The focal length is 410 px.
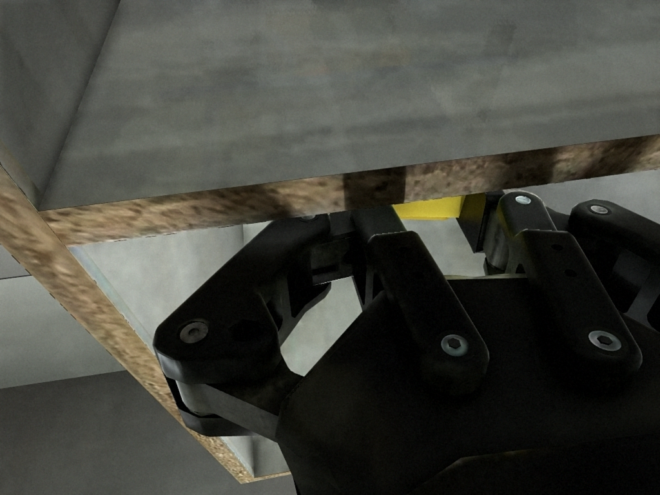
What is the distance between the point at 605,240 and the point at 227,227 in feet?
0.979

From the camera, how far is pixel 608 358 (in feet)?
0.217

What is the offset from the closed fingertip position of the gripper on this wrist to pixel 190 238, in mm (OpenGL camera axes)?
(-108, -24, -60)

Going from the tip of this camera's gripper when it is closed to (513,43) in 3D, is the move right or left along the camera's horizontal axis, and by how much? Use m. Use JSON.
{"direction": "right", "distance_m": 0.026}

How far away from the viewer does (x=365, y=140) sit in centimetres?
10.2

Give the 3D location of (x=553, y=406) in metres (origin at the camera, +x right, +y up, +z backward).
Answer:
(0.036, -0.026, -0.067)

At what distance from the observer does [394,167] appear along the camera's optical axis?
0.314 feet

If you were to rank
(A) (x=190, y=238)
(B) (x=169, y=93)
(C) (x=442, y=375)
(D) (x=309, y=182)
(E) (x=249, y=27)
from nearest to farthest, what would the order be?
(C) (x=442, y=375)
(D) (x=309, y=182)
(B) (x=169, y=93)
(E) (x=249, y=27)
(A) (x=190, y=238)

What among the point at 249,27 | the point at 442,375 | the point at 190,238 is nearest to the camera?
the point at 442,375

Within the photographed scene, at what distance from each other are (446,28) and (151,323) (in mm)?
145

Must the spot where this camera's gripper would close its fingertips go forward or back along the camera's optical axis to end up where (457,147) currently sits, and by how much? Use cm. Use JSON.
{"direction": "back", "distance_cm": 6.2}

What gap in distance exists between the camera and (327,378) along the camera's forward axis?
7.2 cm

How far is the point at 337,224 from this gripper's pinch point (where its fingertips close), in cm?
5.8

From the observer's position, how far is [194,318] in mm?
81

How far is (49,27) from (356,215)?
0.092 m

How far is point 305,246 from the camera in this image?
106mm

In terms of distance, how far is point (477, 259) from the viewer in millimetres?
449

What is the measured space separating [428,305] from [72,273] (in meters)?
0.089

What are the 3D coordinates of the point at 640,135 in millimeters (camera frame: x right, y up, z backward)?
(77, 28, -102)

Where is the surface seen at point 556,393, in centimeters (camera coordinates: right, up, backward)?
(3.8, -2.4, -6.9)

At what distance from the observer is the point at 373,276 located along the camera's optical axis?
98 millimetres

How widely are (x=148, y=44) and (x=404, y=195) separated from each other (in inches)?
3.97

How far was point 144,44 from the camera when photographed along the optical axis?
13.7 centimetres

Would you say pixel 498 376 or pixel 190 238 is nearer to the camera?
pixel 498 376

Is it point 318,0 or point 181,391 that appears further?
point 318,0

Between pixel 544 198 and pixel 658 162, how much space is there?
28.8 cm

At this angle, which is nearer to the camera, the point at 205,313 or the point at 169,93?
the point at 205,313
